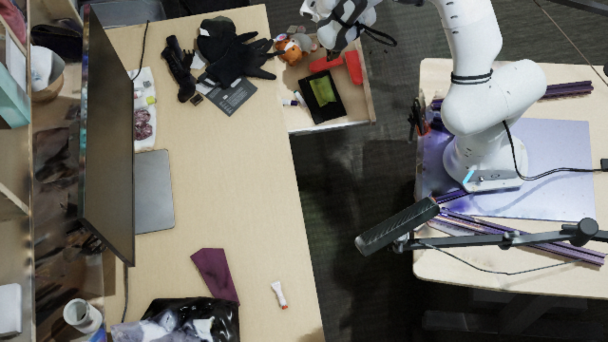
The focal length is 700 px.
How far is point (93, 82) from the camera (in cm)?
159.0
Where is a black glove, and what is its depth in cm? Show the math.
Position in the image: (238, 59)
Opposite edges: (213, 103), (272, 38)
Apparent size = √((272 - 213)² + (103 - 38)²) = 88 px
Real size ≈ 27.4 cm
Depth = focal length · real size / apparent size = 700 · 27.4 / 88 = 218.0 cm
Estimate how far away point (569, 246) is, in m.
1.78
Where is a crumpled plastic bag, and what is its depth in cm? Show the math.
Position in the image: (181, 316)
Opposite edges: (140, 319), (239, 319)
Apparent size = 239 - 140 = 99 px
Real size ≈ 25.5 cm
Depth = focal length · real size / apparent size = 700 · 25.5 / 99 = 180.3 cm
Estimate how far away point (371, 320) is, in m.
2.57
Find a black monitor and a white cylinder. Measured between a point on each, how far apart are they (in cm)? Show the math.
Black monitor: at (124, 189), depth ≈ 173.5 cm
White cylinder: at (72, 316), depth ≈ 178.3 cm
Difference in the image plane ≈ 35.5 cm
Depth difference = 178.3 - 173.5 = 4.8 cm
Distance = √(difference in the image plane² + depth difference²) = √(35.5² + 4.8²) = 35.8 cm
